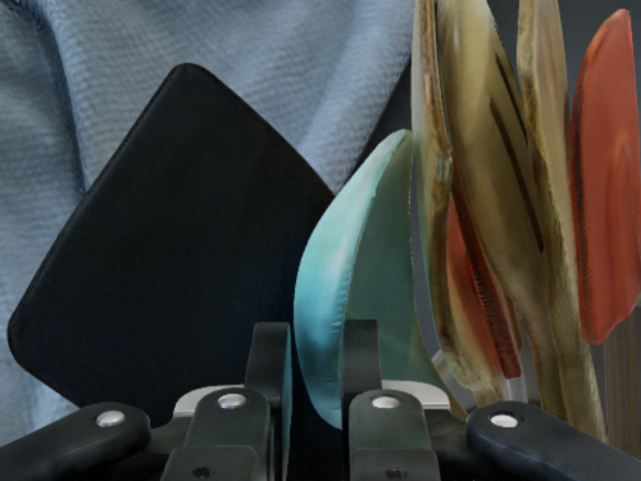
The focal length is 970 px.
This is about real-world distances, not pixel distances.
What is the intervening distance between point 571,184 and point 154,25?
31.4cm

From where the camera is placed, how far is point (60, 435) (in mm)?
149

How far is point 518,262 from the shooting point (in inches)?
9.25

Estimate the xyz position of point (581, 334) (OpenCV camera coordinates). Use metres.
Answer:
(0.076, 0.027, 0.282)

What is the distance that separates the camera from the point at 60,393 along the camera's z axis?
0.621ft

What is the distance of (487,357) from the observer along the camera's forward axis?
0.853 feet

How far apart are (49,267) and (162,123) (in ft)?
0.147

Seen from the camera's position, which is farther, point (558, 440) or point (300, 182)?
point (300, 182)

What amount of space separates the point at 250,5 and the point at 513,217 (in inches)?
12.65

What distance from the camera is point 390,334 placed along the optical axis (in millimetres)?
253

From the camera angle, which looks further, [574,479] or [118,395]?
[118,395]

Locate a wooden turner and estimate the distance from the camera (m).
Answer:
(439, 225), 0.180 m

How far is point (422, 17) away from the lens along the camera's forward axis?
0.207m

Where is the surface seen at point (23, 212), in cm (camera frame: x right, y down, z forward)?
(-14.4, -1.4, 47.6)

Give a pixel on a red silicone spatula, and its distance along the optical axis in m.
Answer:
(608,221), 0.269 m

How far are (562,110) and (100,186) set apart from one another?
0.381 ft

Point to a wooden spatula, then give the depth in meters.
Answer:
[549,59], 0.222 meters

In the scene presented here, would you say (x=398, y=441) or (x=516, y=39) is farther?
(x=516, y=39)

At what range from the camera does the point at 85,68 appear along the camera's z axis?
0.477 meters

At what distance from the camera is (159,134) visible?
8.69 inches
